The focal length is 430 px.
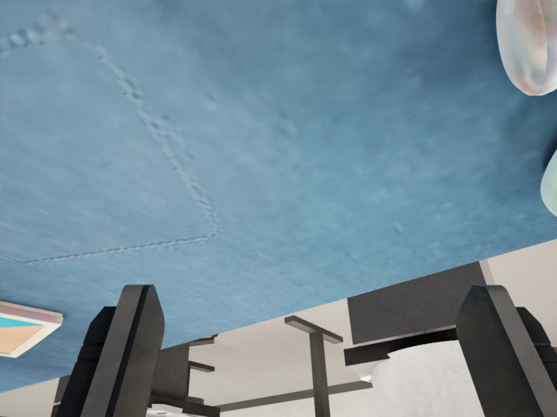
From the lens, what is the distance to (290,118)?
0.167m

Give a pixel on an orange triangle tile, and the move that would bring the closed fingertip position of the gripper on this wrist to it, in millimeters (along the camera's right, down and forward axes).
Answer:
[10,341], offset (-235, 89, 236)

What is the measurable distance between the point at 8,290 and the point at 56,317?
0.155 feet

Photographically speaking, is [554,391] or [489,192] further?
[489,192]

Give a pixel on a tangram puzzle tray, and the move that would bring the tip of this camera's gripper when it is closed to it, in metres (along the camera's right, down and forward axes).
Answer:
[52, 324], offset (-0.183, 0.067, 0.205)

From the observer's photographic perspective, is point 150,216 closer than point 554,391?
No

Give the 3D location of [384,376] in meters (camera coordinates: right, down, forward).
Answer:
(0.108, 0.171, 0.436)

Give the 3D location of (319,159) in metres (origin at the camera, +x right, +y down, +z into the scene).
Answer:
(0.018, -0.021, 0.189)

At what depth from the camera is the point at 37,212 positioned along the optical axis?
0.216 metres

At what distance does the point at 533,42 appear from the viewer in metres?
0.107

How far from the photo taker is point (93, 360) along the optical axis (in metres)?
0.100

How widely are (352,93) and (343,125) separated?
0.017 meters

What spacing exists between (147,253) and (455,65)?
0.193 m

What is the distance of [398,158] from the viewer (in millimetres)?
190

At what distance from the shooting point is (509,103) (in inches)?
6.47

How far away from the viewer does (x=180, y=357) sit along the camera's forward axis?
72.1 centimetres

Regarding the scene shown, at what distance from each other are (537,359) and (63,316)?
1.114ft

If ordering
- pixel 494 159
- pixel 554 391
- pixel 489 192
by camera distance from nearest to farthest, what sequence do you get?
pixel 554 391 < pixel 494 159 < pixel 489 192

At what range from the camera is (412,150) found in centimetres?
18.6
